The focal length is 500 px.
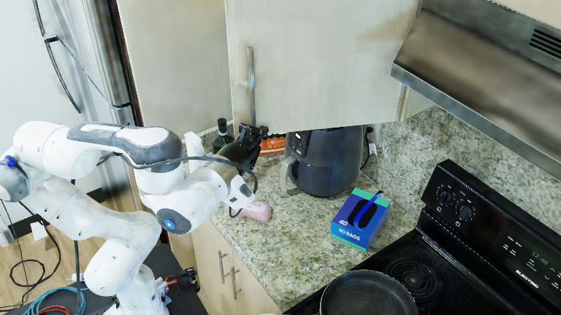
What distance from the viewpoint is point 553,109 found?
2.641 feet

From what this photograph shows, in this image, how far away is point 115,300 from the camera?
4.718 ft

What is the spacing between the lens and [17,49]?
231.3cm

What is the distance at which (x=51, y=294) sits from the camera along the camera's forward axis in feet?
5.500

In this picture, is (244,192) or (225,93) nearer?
(244,192)

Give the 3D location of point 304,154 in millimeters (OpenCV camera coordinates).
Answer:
(83, -12, 1740)

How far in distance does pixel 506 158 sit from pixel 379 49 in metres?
0.539

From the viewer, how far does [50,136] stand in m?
1.057

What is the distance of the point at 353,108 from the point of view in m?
1.203

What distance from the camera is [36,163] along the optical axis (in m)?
1.072

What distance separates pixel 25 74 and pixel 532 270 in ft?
7.523

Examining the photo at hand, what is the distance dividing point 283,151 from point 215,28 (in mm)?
569

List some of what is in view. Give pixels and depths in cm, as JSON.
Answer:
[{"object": "fridge door", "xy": [96, 45], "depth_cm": 158.8}, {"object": "blue box", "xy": [363, 227], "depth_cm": 165.7}, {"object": "air fryer basket", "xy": [302, 172], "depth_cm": 179.2}]

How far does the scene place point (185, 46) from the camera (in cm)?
172.4

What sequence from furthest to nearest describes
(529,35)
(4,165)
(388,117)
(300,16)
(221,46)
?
1. (221,46)
2. (388,117)
3. (4,165)
4. (300,16)
5. (529,35)

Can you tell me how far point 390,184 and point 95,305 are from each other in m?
1.112

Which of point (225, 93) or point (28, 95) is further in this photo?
point (28, 95)

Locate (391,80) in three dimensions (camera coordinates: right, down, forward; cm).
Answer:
(26.0, -18.1, 116.7)
